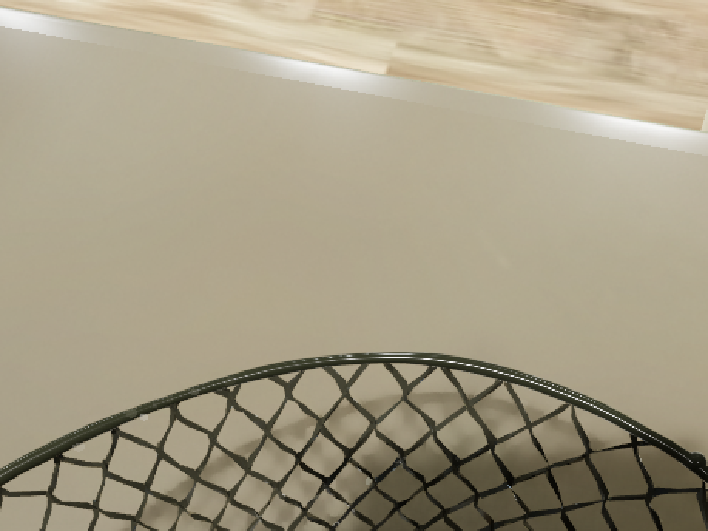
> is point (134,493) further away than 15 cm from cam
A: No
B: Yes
B: Yes
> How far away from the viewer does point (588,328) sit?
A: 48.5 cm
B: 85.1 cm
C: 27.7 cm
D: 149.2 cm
C: 27.7 cm
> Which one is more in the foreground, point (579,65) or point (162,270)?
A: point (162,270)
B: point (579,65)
A: point (162,270)
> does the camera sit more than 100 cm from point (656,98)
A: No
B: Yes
B: Yes
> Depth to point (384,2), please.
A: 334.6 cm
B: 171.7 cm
B: 171.7 cm
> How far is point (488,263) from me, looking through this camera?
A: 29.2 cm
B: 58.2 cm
A: 29.2 cm
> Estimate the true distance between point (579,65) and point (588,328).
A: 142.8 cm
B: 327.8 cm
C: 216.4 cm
A: 142.8 cm
